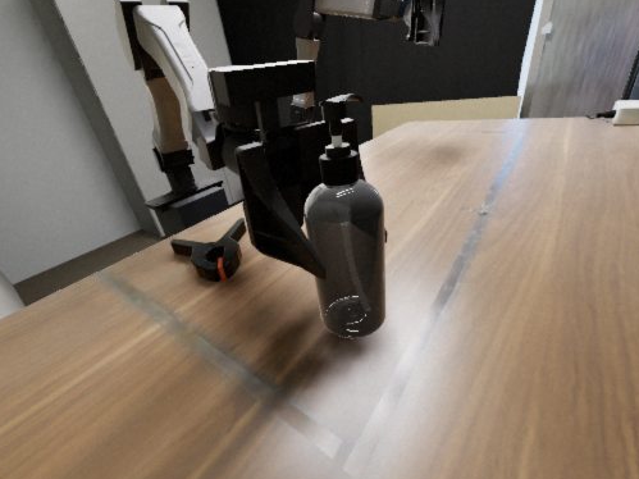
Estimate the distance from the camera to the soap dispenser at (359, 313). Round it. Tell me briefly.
The depth at the soap dispenser at (359, 313) is 10 in.
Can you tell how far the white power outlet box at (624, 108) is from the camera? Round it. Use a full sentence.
The image puts the white power outlet box at (624, 108) at a depth of 31 in.
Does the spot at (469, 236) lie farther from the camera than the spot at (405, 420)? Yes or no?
Yes
